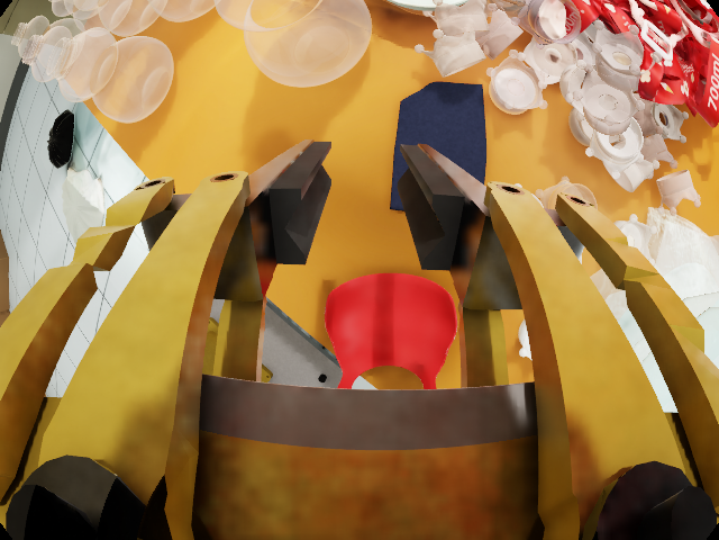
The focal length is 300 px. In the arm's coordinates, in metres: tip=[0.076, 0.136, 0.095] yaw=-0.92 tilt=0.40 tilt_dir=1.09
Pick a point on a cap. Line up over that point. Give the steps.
Cap: pixel (611, 56)
Where the gripper would land: (387, 183)
Gap right in the image ≈ 0.157 m
Gap up in the image ≈ 0.103 m
Image right, in the arm's axes = (cos(yaw), sin(yaw)) = (cos(-0.92), sin(-0.92)) = (0.606, -0.796)
Image up, in the arm's axes = (-sin(yaw), cos(yaw)) = (0.796, 0.606)
Move = gap right × image right + gap up × image up = 0.157 × (0.606, -0.796) + 0.103 × (0.796, 0.606) = (0.177, -0.063) m
Goal = tip + move = (0.076, 0.136) + (0.177, -0.063) = (0.253, 0.073) m
Length of the move = √(0.177² + (-0.063)²) = 0.188 m
Lined up before the move (within 0.02 m)? 0.188 ≥ 0.02, so no
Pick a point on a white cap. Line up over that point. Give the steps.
White cap: pixel (513, 82)
Where the gripper would land: (387, 183)
Gap right in the image ≈ 0.099 m
Gap up in the image ≈ 0.090 m
Image right, in the arm's axes = (cos(yaw), sin(yaw)) = (cos(-0.92), sin(-0.92)) = (0.606, -0.796)
Image up, in the arm's axes = (-sin(yaw), cos(yaw)) = (0.796, 0.606)
Move = gap right × image right + gap up × image up = 0.099 × (0.606, -0.796) + 0.090 × (0.796, 0.606) = (0.132, -0.024) m
Goal = tip + move = (0.076, 0.136) + (0.132, -0.024) = (0.208, 0.112) m
Length of the move = √(0.132² + (-0.024)²) = 0.134 m
Lined up before the move (within 0.02 m)? 0.134 ≥ 0.02, so no
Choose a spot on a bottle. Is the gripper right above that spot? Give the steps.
Bottle: pixel (134, 84)
Where the gripper would land: (387, 183)
Gap right in the image ≈ -0.234 m
Gap up in the image ≈ 0.104 m
Image right, in the arm's axes = (cos(yaw), sin(yaw)) = (cos(-0.92), sin(-0.92)) = (0.606, -0.796)
Image up, in the arm's axes = (-sin(yaw), cos(yaw)) = (0.796, 0.606)
Move = gap right × image right + gap up × image up = -0.234 × (0.606, -0.796) + 0.104 × (0.796, 0.606) = (-0.059, 0.249) m
Goal = tip + move = (0.076, 0.136) + (-0.059, 0.249) = (0.017, 0.385) m
Length of the move = √((-0.059)² + 0.249²) = 0.256 m
Lined up (within 0.02 m)? 0.256 ≥ 0.02, so no
